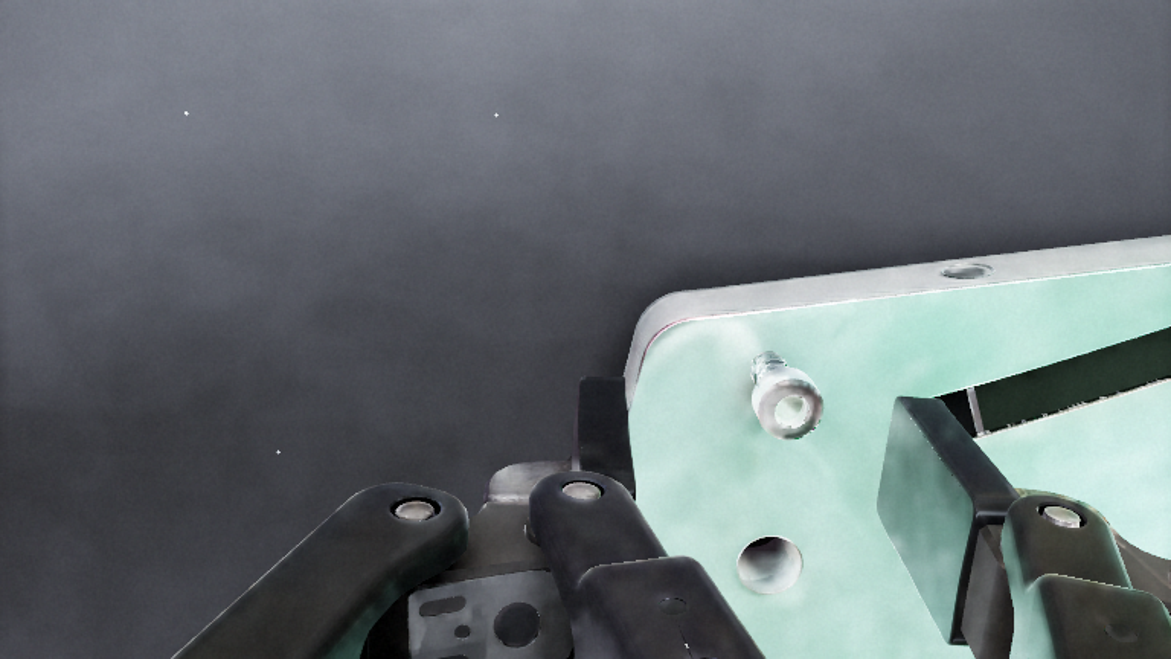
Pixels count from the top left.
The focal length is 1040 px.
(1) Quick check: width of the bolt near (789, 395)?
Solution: 12 millimeters
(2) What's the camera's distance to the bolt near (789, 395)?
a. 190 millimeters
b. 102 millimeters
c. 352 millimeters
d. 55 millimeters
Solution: a.
